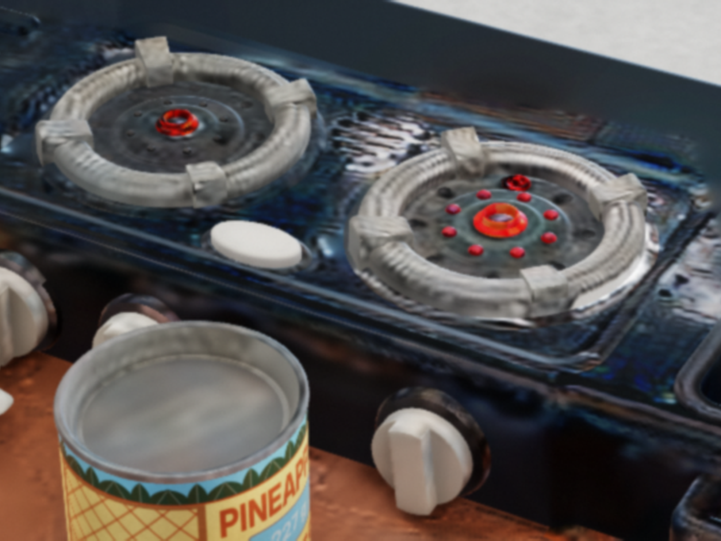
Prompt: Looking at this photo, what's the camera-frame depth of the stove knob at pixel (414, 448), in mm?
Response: about 703 mm

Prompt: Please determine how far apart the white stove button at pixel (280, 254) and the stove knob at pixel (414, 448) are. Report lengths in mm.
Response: about 78 mm

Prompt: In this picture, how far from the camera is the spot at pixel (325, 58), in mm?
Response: about 841 mm

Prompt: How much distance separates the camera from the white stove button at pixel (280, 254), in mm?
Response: about 747 mm

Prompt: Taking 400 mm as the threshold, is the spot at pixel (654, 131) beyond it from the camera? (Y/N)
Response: Y

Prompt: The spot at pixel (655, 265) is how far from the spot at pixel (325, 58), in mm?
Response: about 149 mm

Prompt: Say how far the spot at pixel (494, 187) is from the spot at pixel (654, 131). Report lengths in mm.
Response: about 58 mm

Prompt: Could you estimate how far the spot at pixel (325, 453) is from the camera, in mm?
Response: about 744 mm

